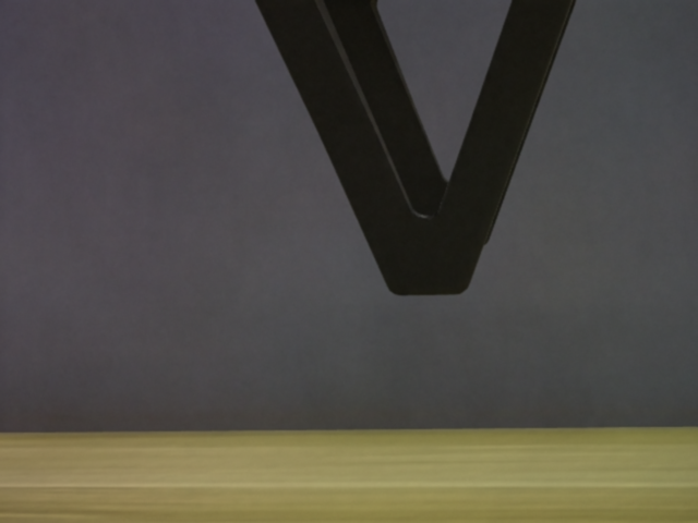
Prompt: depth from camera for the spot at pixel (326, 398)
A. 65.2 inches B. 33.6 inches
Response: B. 33.6 inches

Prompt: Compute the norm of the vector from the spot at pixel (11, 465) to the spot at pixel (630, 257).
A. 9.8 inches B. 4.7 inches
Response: A. 9.8 inches

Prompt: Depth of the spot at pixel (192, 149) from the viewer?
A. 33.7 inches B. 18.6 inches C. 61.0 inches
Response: A. 33.7 inches

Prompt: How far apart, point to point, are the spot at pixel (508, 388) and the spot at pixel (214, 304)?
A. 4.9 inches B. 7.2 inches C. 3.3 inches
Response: A. 4.9 inches

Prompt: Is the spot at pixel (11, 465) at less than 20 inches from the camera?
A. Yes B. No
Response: B. No

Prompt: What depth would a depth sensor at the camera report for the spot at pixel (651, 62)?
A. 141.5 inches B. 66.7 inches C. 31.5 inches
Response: C. 31.5 inches

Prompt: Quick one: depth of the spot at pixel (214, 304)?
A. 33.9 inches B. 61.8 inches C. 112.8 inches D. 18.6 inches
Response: A. 33.9 inches

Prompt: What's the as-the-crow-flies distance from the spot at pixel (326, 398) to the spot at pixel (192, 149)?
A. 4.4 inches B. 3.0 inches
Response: A. 4.4 inches

